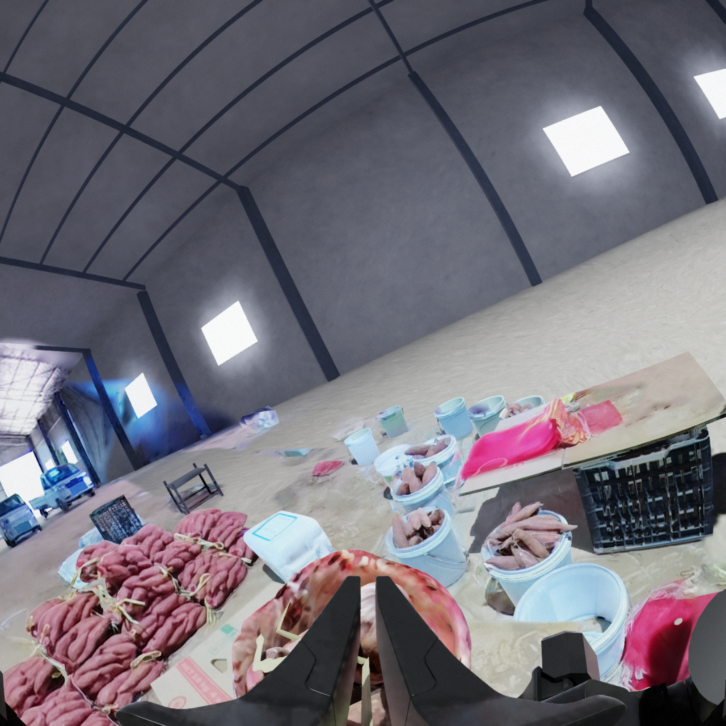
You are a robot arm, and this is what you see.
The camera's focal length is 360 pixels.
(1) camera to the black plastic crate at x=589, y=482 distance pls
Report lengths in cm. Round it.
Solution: 69 centimeters.
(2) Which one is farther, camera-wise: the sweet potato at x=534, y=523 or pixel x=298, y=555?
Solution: Pixel x=298, y=555.
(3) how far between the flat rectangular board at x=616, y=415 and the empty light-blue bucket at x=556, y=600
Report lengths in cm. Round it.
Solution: 48 centimeters.
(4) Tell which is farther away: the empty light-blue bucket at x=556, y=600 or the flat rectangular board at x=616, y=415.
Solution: The flat rectangular board.
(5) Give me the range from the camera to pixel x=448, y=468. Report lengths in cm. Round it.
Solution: 145 centimeters.
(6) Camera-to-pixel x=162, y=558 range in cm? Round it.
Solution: 132 centimeters.
